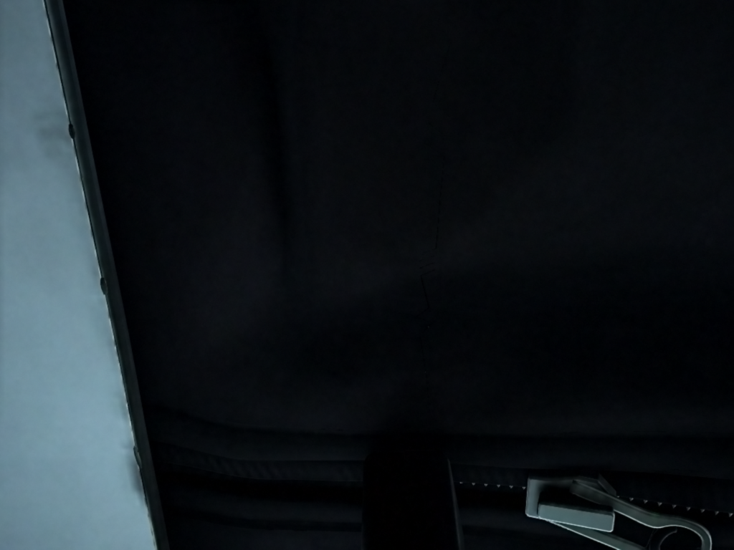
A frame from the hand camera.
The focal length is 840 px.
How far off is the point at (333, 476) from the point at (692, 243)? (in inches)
Estimated: 2.6 inches.
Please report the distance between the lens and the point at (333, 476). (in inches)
5.4 inches or so.
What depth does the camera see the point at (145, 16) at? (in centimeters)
I'd say 10.6 centimeters.
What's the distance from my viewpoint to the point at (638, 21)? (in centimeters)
That's 9.6 centimeters.
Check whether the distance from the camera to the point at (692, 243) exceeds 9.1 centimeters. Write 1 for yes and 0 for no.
1
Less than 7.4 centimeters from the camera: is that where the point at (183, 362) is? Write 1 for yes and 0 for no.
0
